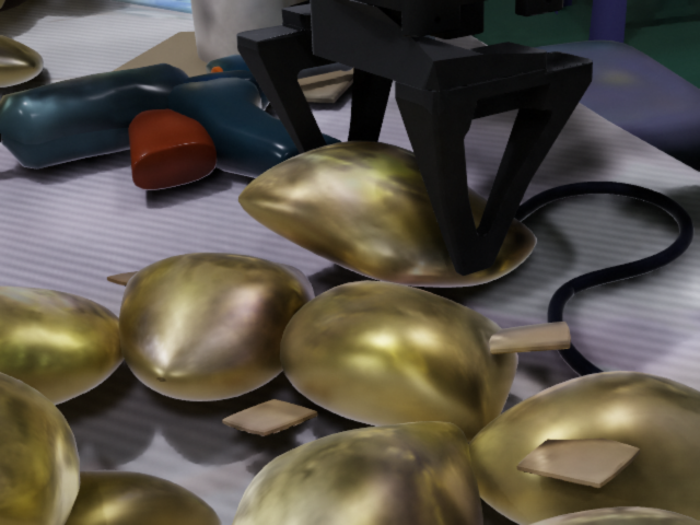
Q: Work out how far the spot at (481, 480) is from the camera's viewpoint. Give it in m. Digits only.
A: 0.301
Q: The dark navy power cord at pixel (649, 197) closer than 0.7 m to the lens? Yes or no?
A: Yes
Q: Which is nearest the camera out of the spot at (63, 225) and the spot at (458, 161)?
A: spot at (458, 161)
Q: How far back from the lens is the spot at (634, 65), in m? Digits only.
A: 1.421
Q: how far is it the dark navy power cord at pixel (649, 197) to the spot at (533, 315)
Give it in m. Digits only.
A: 0.104
Q: How far away does the spot at (533, 315) sit from the point where this was shot, in m? Digits only.
A: 0.420
Q: Need depth of the spot at (152, 458) from the camera. Give it in m. Digits only.
A: 0.358
